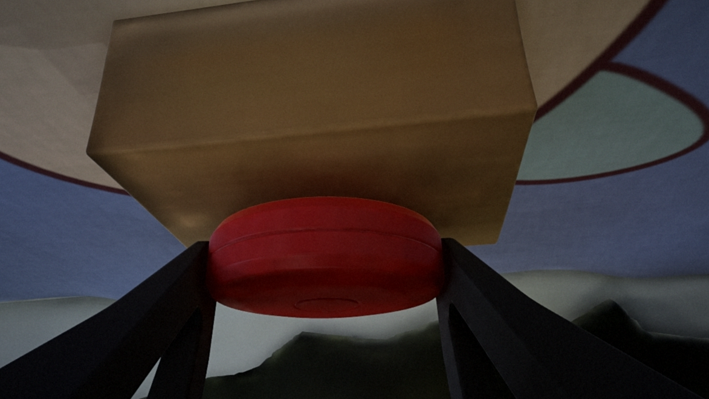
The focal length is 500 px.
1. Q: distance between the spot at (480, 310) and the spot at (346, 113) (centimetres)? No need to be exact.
My estimate is 4 cm.
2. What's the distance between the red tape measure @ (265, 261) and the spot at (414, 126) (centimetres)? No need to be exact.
Roughly 4 cm in a straight line.
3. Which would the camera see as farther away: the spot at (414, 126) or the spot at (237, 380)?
The spot at (237, 380).
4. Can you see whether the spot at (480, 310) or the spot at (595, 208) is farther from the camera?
The spot at (595, 208), it's more distant.
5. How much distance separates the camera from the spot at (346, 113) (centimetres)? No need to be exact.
Its depth is about 9 cm.
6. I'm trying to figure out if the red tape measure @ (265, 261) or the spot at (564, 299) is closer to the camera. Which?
Should be the red tape measure @ (265, 261).
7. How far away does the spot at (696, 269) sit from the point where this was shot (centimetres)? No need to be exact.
I'd say 23 cm.
